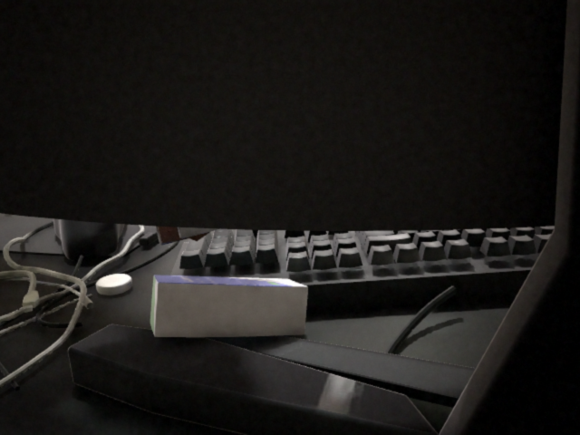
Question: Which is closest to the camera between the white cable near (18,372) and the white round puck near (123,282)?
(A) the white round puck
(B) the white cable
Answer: (B) the white cable

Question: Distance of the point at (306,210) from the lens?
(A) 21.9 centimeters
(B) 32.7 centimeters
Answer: (B) 32.7 centimeters

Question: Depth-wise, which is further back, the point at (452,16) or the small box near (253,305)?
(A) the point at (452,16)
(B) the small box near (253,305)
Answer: (B) the small box near (253,305)

